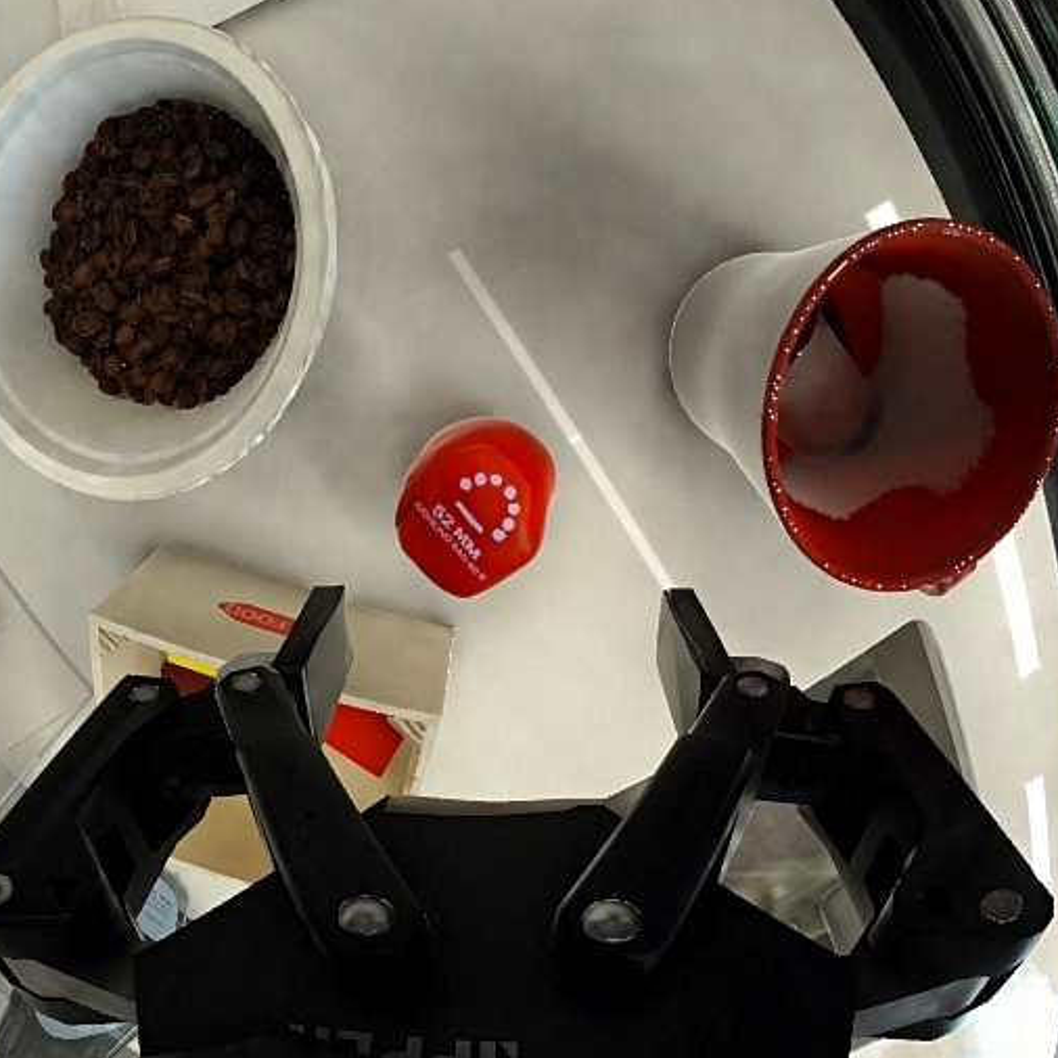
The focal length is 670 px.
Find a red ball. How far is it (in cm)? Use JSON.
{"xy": [467, 481], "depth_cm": 20.3}
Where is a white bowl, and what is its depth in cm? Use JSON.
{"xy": [15, 182], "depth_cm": 18.1}
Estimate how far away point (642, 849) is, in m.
0.07
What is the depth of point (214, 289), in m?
0.21
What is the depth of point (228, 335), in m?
0.21
